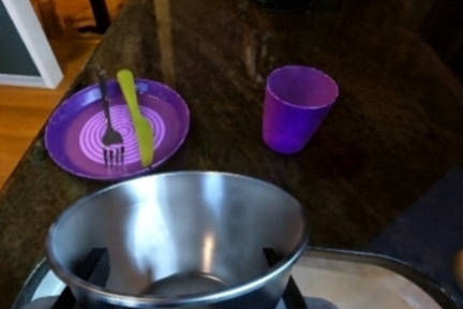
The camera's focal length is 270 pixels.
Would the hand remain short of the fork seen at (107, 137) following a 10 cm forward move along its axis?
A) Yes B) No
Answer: A
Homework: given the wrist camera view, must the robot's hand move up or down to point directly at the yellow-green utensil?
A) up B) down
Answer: A
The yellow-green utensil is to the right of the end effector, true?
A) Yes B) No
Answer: B
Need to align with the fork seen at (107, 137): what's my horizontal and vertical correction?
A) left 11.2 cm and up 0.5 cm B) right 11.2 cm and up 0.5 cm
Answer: A
